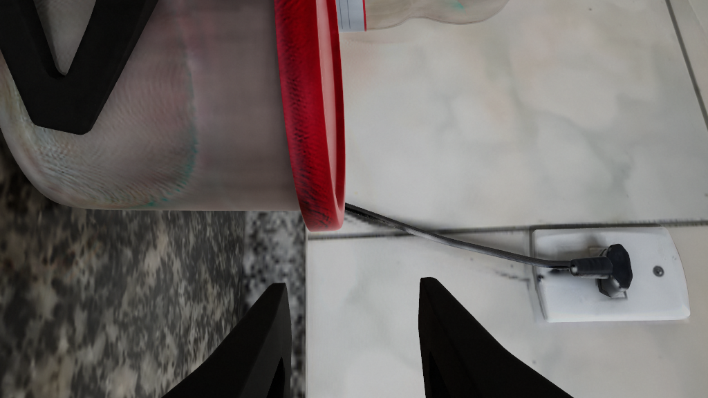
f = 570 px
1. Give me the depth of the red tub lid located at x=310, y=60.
Approximately 5.4 in
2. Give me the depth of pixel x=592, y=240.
Approximately 19.6 in
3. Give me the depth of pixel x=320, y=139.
Approximately 5.7 in
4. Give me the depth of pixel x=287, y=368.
Approximately 4.4 in
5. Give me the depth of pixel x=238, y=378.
Approximately 3.0 in
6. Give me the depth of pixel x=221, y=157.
Approximately 6.2 in
